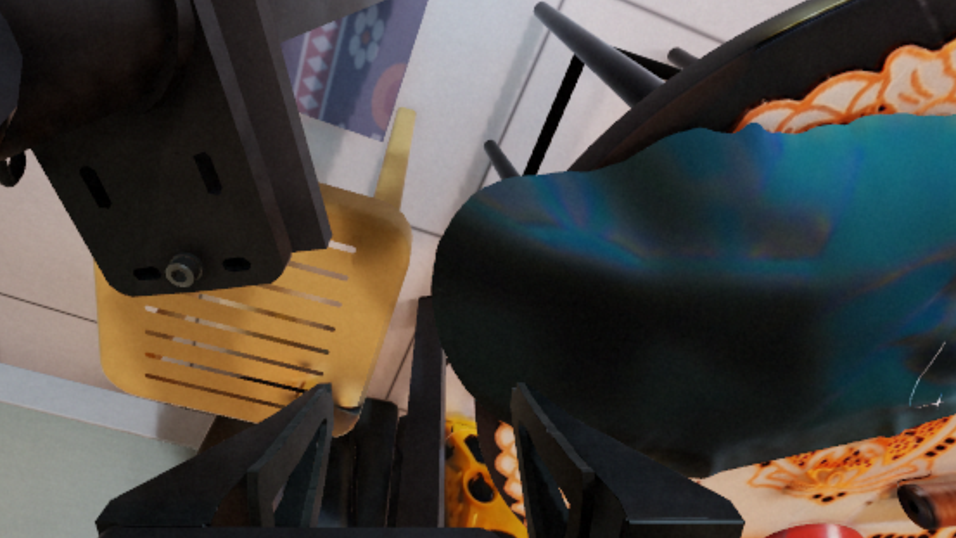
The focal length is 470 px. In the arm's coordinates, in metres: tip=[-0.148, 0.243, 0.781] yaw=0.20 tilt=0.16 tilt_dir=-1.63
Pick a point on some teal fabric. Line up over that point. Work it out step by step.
Teal fabric: pixel (846, 246)
Where the gripper would land: (443, 59)
Error right in the picture ~ 0.174 m
Error up in the picture ~ 0.027 m (measured parallel to the ground, though from here the point appears below the landing spot)
Picture right, in the arm's axes = (cos(yaw), sin(yaw)) = (cos(0.20), sin(0.20)) = (0.980, 0.199)
Picture up, in the arm's axes = (-sin(yaw), cos(yaw)) = (-0.199, 0.980)
Move = error right * picture right + error up * picture up = 0.174 * (0.980, 0.199) + 0.027 * (-0.199, 0.980) = (0.165, 0.061) m
Goal = tip + move = (-0.148, 0.243) + (0.165, 0.061) = (0.017, 0.304) m
Distance to move = sqrt(0.165**2 + 0.061**2) = 0.176 m
Lined up to begin with (within 0.02 m)? 0.176 >= 0.02, so no
